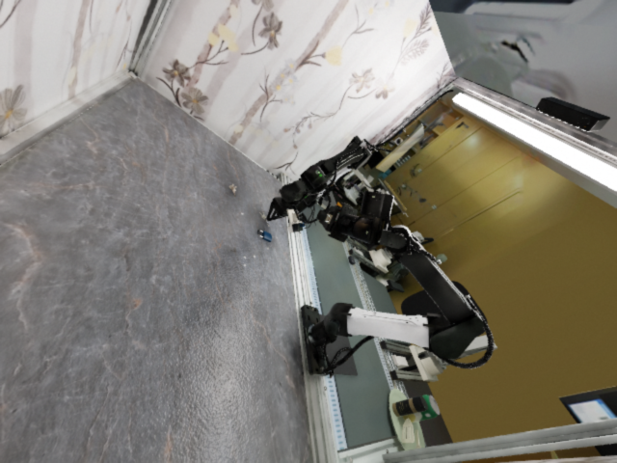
Taking depth into account, what's the distance between point x=443, y=88 and point x=272, y=300? [inches] Leave out the unit.
Answer: 48.5
What's the distance to point x=443, y=88 from the camera position? [inches] Leave out the unit.
Answer: 42.1
does the camera sit more than 50 inches from point x=169, y=184
Answer: No
Depth of point x=152, y=427 from the viewer? [inches] Leave out the unit.
Answer: 13.7
How far away from the viewer does point x=412, y=299 sit? [inches] Leave out the unit.
Answer: 80.2
Say the depth of point x=293, y=50. [inches] Leave out the unit.
Answer: 35.9
what is distance between point x=293, y=50 and point x=152, y=427
[inches] Leave out the unit.
Answer: 47.2
What depth would a depth sensor at the camera report for point x=272, y=300? [inches] Leave out the unit.
Answer: 27.0
